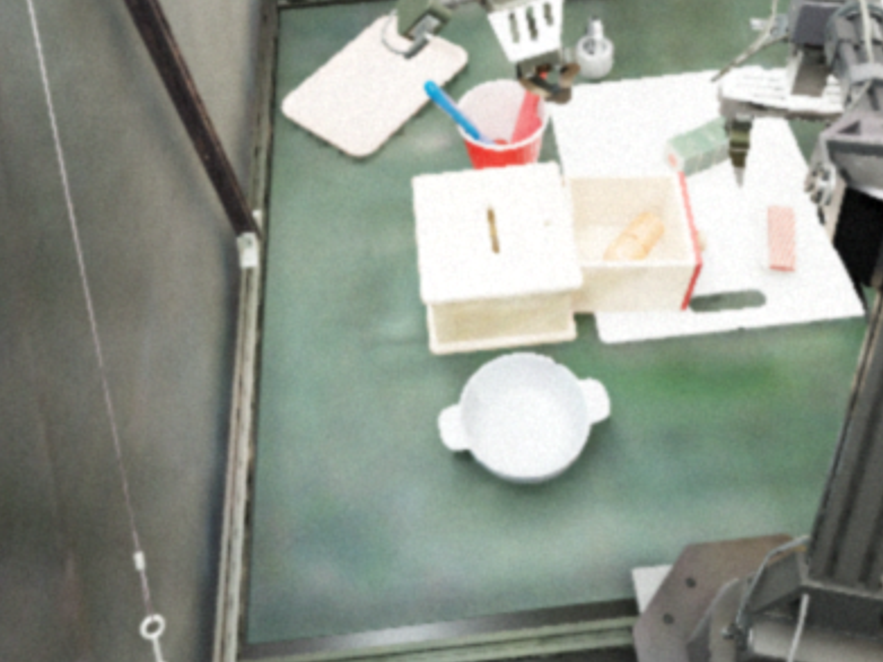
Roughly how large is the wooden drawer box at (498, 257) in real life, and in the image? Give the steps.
Real span ≈ 18.2 cm
Edges: (489, 169), (508, 347)
Apparent span = sqrt((508 - 489)^2 + (347 - 169)^2) = 179 px
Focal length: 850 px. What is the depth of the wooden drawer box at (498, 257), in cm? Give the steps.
Distance from the camera = focal length * real span / apparent span = 850 * 18.2 / 179 = 86.4 cm
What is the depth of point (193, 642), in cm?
72.5
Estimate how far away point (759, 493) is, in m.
0.769
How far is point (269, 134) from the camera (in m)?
1.065
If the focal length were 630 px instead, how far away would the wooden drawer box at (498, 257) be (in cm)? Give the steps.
Distance from the camera = focal length * real span / apparent span = 630 * 18.2 / 179 = 64.1 cm
